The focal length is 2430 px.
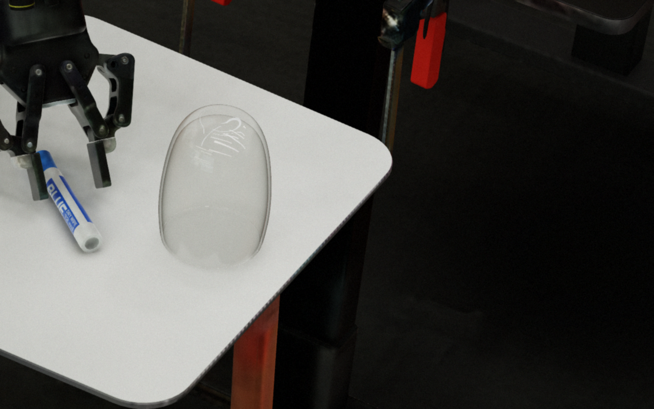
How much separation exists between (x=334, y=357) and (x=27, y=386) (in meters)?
0.399

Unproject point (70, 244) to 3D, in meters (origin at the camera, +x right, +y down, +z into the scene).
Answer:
(-0.202, 0.031, 1.917)

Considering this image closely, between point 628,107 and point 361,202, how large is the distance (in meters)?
1.313

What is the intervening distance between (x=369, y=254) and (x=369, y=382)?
23.2 centimetres

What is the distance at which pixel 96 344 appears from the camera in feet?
5.993

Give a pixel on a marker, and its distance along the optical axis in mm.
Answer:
(69, 201), 1931 mm

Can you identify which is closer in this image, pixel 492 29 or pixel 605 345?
pixel 605 345

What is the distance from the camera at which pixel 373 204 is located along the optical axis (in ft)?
9.934

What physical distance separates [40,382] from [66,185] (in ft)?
2.630

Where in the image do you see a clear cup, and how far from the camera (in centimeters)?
(212, 163), 185.2 centimeters

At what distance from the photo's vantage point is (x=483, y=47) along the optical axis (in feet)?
10.923

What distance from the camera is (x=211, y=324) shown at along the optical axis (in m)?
1.858

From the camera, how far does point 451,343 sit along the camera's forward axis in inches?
111.58

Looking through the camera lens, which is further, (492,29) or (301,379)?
(492,29)

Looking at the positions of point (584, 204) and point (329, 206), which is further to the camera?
point (584, 204)

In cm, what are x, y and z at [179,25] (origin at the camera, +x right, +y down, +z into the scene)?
(-20.0, -24.3, 329.9)

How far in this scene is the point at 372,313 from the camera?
9.391 feet

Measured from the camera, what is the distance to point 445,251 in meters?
2.969

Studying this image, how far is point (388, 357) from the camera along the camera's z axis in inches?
110.39
